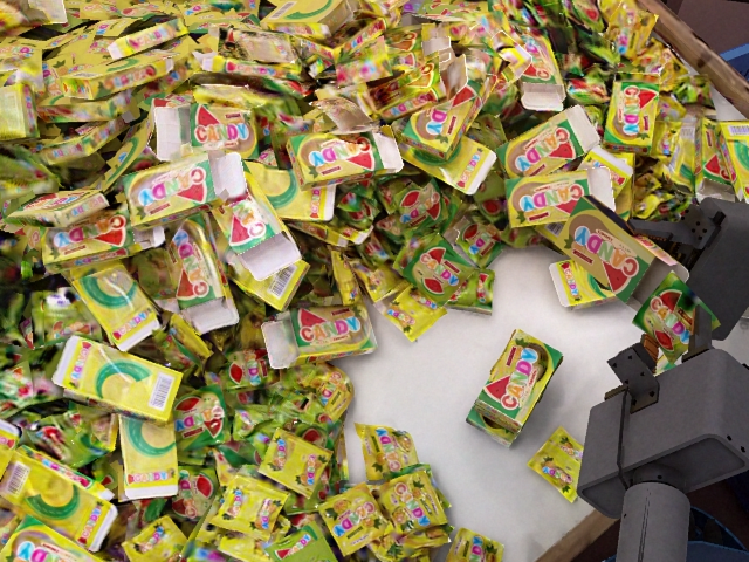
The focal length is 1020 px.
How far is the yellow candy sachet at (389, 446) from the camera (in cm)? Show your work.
True size ≈ 5.6 cm
Opposite edges: (363, 452), (413, 441)
Apparent size = √((413 − 363)² + (452 − 441)²) = 51 px
Depth = focal length × true size ÷ apparent size = 1020 × 5.6 ÷ 51 = 112.0 cm
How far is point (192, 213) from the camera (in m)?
1.039
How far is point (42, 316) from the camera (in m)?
1.071
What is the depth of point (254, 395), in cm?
110.8
